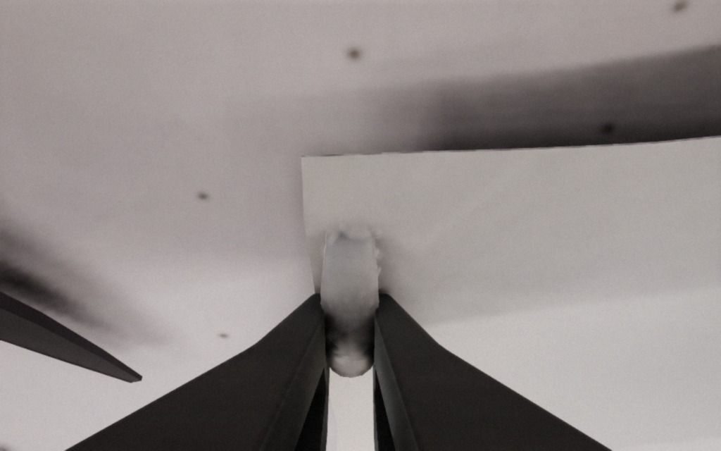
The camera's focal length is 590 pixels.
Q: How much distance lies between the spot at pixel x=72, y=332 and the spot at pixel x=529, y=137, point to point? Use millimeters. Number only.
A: 110
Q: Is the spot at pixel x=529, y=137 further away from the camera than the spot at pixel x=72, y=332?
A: No.
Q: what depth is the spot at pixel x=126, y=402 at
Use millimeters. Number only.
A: 187
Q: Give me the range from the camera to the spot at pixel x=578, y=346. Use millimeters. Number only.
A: 119
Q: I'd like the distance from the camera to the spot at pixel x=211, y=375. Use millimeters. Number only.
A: 65
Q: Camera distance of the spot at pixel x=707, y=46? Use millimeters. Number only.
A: 89
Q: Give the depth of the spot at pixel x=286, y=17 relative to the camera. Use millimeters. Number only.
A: 87
